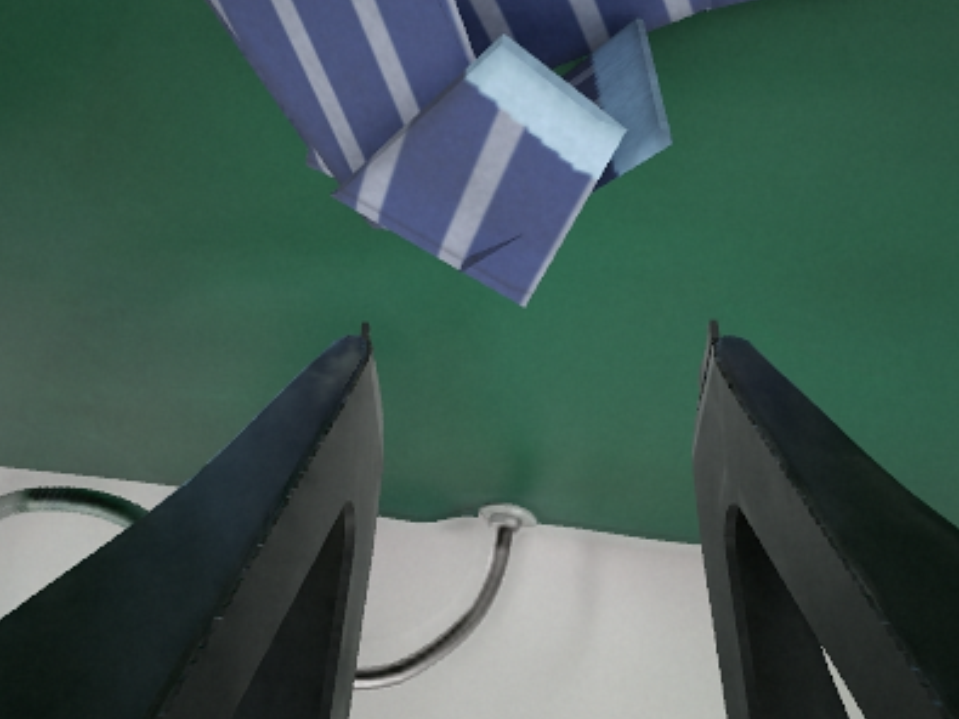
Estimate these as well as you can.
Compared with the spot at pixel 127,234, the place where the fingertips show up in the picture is lower.
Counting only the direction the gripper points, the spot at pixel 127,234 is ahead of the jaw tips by 283 mm.
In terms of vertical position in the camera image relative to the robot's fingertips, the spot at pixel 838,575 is further down.
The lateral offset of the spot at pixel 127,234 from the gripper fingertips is 194 mm left.
